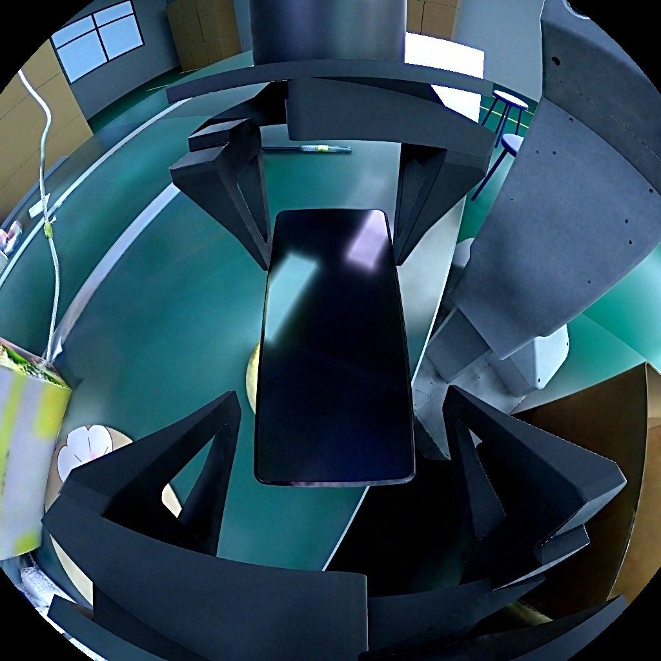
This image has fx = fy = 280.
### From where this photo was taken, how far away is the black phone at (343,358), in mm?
Roughly 126mm from the viewpoint.

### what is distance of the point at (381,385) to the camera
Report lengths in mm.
Approximately 121mm.

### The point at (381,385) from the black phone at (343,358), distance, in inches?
I get 0.8in.

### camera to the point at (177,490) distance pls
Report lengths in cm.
The point at (177,490) sits about 18.5cm away.

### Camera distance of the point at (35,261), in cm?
The point at (35,261) sits about 31.8cm away.

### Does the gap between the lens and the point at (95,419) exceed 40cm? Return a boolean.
False

